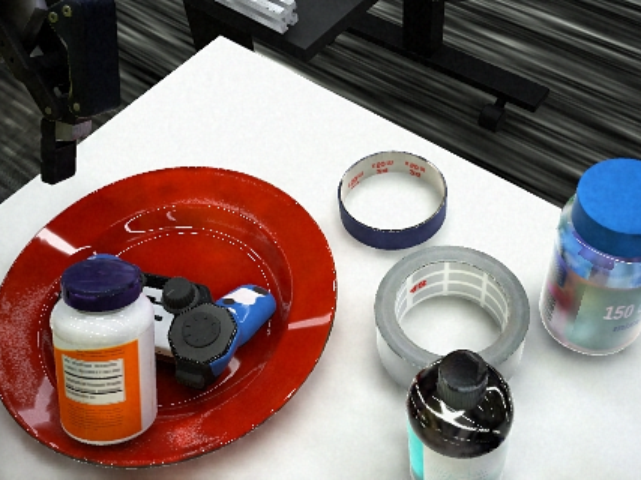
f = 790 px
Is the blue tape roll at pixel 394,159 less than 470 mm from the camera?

no

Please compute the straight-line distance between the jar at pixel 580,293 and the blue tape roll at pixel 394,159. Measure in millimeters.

214

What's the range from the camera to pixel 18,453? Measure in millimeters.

543

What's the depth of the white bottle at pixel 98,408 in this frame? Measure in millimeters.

495

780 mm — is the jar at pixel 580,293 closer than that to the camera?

yes

